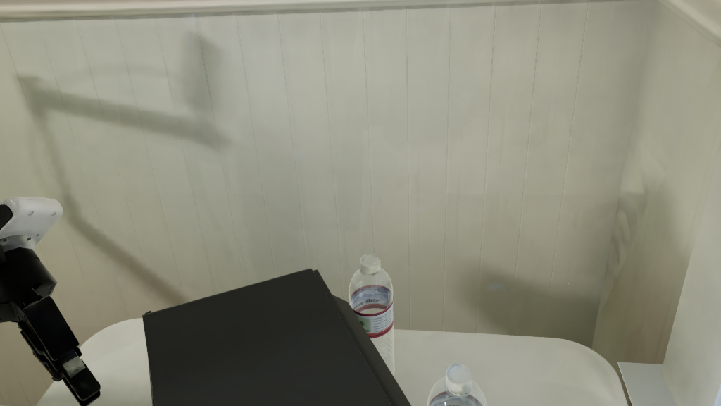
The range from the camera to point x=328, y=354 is 60 cm.
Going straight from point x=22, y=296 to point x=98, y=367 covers 32 cm.
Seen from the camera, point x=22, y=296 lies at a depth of 62 cm.
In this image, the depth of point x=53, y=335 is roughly 60 cm.
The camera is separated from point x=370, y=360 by 60 cm.
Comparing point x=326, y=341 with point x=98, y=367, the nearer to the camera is point x=326, y=341.
